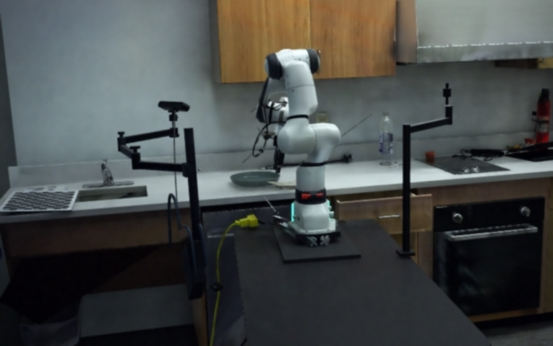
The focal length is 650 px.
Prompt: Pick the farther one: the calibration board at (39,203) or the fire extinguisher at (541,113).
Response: the fire extinguisher

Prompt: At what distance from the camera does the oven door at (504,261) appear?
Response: 3.33 m

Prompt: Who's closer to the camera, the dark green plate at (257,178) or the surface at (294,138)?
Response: the surface at (294,138)

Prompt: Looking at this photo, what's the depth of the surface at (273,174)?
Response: 3.30 m

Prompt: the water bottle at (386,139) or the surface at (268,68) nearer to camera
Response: the surface at (268,68)

